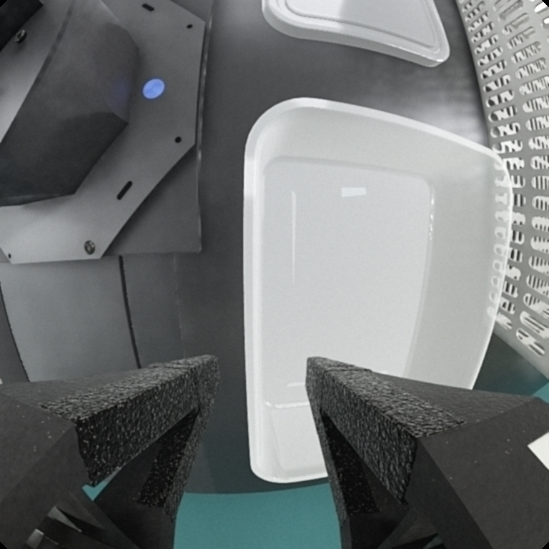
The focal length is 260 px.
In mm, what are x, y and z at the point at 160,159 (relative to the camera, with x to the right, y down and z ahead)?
(-61, -61, 122)

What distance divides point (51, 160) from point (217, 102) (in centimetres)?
9.9

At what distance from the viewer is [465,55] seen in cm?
13.8

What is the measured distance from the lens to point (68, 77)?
0.188 ft

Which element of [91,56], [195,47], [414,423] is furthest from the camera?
[195,47]

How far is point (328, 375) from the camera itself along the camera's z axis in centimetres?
6.6

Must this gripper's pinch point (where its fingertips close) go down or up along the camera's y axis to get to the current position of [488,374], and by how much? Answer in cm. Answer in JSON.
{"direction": "down", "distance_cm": 8.4}

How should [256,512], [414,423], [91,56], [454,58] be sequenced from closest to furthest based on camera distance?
[414,423] → [91,56] → [454,58] → [256,512]

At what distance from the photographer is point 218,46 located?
122 millimetres

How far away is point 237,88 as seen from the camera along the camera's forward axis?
13.2 centimetres

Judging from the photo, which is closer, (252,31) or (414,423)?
(414,423)

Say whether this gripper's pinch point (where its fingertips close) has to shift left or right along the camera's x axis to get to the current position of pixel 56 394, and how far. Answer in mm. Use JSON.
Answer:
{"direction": "left", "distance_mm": 35}

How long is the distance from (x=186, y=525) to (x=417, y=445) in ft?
1.382

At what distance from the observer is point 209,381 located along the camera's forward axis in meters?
0.085

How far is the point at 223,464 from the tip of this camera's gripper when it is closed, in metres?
0.181

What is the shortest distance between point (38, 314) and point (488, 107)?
0.406m

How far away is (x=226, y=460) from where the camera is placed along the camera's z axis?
197mm

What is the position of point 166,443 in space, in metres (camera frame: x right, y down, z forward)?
(-0.032, 0.050, 0.062)

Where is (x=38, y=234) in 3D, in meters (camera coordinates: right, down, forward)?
(-0.152, -0.025, 0.120)

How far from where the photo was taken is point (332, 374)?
0.065m

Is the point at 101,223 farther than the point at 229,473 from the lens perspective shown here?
No

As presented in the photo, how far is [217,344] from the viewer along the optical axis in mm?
168

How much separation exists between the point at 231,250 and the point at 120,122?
0.099 m

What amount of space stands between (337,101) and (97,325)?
0.221 metres

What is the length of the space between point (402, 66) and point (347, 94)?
62 millimetres

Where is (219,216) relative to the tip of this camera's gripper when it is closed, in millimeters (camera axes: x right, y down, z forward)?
(-28, -70, 56)
